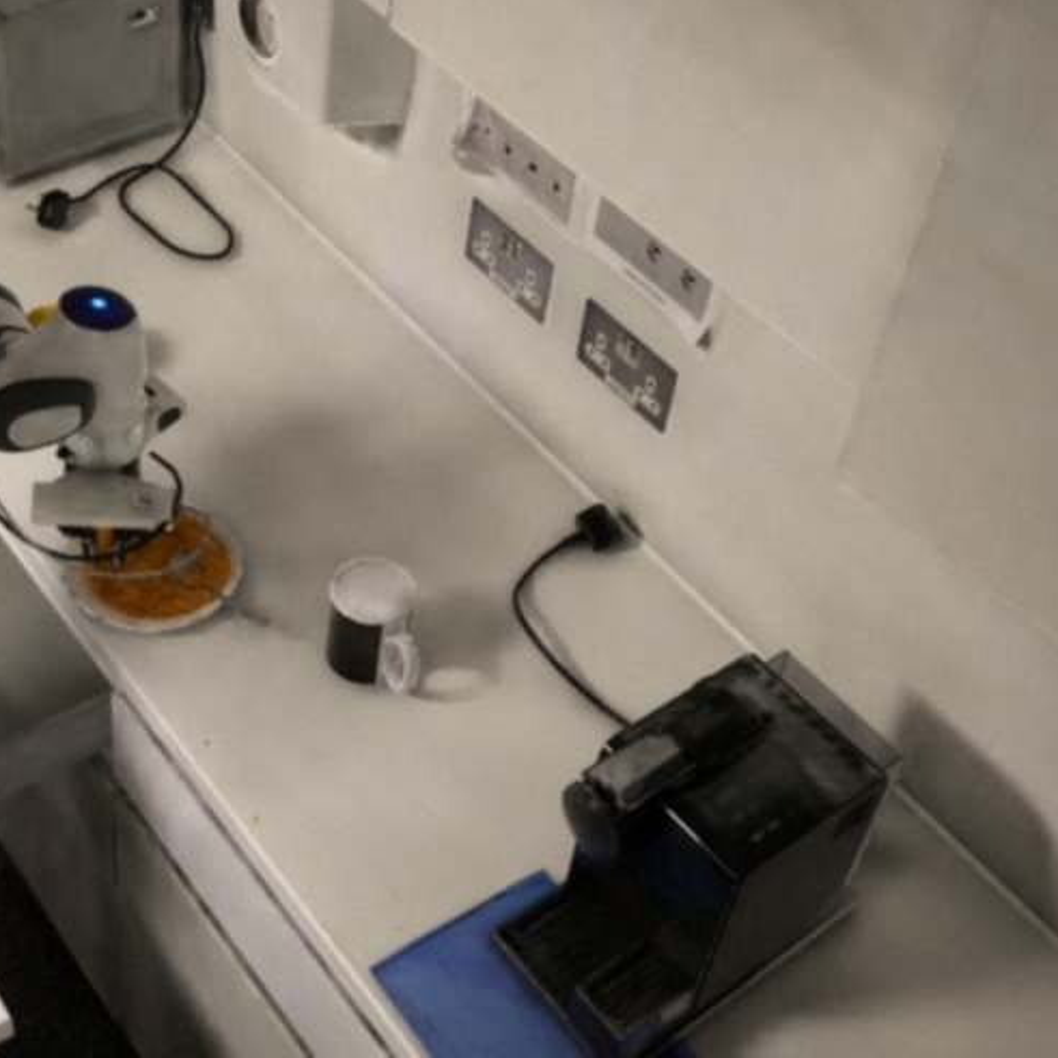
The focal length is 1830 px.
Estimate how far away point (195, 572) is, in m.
1.923
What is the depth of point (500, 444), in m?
2.139
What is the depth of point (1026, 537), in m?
1.098
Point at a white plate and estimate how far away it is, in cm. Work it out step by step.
Position in the image: (154, 602)
Edge pixels: (71, 596), (221, 605)
Size in pixels = √((221 − 71)² + (605 − 596)²) = 150 px
True size ≈ 15.4 cm
Depth = focal length × true size / size in pixels = 1830 × 15.4 / 150 = 187.9 cm
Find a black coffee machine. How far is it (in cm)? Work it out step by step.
Position in the image: (673, 882)
Edge pixels: (521, 980), (866, 722)
Size in pixels = √((866 − 521)² + (980 − 722)²) = 431 px
True size ≈ 37.8 cm
Depth = focal length × true size / size in pixels = 1830 × 37.8 / 431 = 160.5 cm
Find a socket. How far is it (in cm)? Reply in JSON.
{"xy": [651, 395], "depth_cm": 192.9}
